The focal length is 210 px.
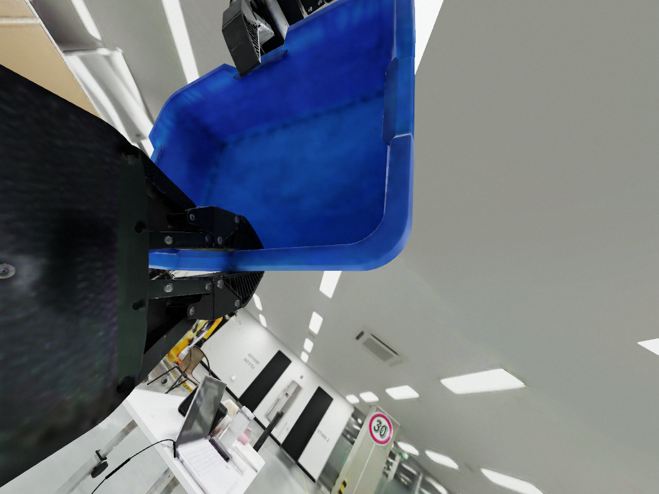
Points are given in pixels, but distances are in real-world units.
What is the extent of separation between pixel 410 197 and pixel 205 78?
0.303 m

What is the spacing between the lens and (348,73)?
0.739ft

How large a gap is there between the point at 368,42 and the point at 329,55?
4.0 cm

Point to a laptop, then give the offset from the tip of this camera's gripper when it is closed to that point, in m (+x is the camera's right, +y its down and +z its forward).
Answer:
(204, 453), offset (-0.446, 0.839, 0.694)

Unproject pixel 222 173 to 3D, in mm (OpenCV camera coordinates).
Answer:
(-160, -109, 321)

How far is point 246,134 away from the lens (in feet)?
1.038

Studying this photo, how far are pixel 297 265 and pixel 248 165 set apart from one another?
0.236 meters

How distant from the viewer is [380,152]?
21.4 cm

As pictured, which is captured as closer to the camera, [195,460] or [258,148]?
[258,148]

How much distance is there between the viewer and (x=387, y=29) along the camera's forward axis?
18.8 centimetres

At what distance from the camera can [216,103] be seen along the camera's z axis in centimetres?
28.6

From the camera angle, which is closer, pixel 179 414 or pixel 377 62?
pixel 377 62

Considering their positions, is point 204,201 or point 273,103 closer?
point 273,103

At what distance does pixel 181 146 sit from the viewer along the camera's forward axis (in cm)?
29.9

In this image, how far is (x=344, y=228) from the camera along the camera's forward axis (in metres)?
0.205

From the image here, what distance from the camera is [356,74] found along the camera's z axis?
0.224 meters

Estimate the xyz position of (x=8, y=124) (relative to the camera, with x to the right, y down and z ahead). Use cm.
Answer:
(-6.2, -2.3, 4.1)

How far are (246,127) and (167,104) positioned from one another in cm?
10.1
